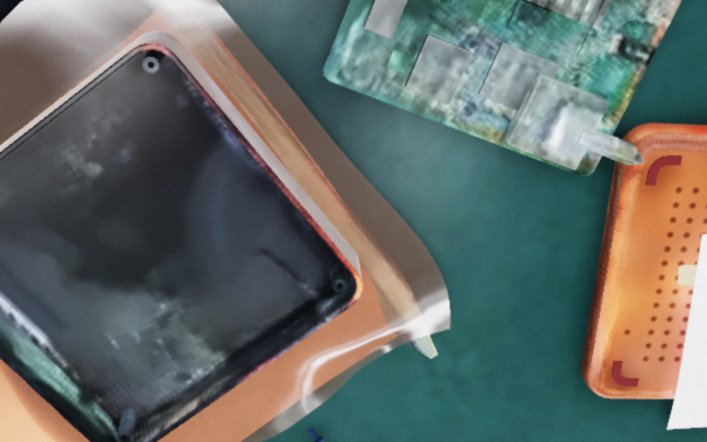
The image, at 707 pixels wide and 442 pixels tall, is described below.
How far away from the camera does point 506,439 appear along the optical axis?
0.465m

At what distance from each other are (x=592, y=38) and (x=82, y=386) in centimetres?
25.7

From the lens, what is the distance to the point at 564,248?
429mm

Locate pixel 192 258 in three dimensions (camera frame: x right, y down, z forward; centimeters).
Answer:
(-6.6, 1.5, 41.1)

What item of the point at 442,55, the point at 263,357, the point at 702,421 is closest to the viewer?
the point at 442,55

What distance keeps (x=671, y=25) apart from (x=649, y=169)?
0.057 metres

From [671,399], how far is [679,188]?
0.113 meters

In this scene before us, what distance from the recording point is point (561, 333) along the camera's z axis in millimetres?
445

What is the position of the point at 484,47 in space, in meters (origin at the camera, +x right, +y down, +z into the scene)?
(0.051, -0.068, 0.389)

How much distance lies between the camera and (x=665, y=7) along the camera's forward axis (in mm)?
388

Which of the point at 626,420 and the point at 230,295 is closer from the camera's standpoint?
the point at 230,295

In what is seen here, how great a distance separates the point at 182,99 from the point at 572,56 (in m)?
0.154

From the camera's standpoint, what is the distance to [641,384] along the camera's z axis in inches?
17.45

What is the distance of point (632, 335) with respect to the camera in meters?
0.433

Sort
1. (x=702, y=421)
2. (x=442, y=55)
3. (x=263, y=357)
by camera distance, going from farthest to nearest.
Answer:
(x=702, y=421) > (x=263, y=357) > (x=442, y=55)

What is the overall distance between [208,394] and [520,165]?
160mm

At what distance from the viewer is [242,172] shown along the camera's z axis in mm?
399

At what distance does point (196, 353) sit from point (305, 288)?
56 millimetres

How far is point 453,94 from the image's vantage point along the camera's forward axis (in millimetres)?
392

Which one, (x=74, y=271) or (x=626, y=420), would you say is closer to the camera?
(x=74, y=271)

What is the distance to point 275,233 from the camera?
1.344 ft

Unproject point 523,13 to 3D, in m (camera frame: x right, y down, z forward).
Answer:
(0.066, -0.080, 0.384)

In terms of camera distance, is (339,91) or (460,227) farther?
(460,227)
